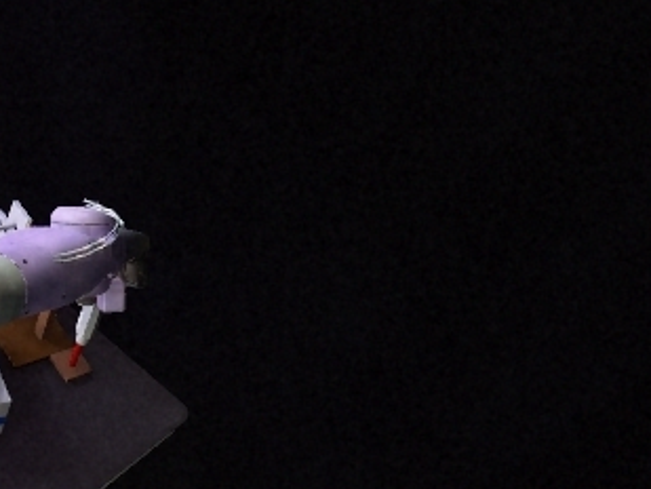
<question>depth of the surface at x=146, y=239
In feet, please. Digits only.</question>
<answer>5.0</answer>
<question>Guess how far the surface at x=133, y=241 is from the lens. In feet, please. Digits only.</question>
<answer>4.8</answer>
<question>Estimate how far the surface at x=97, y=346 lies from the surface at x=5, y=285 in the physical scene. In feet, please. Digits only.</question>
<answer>2.0</answer>
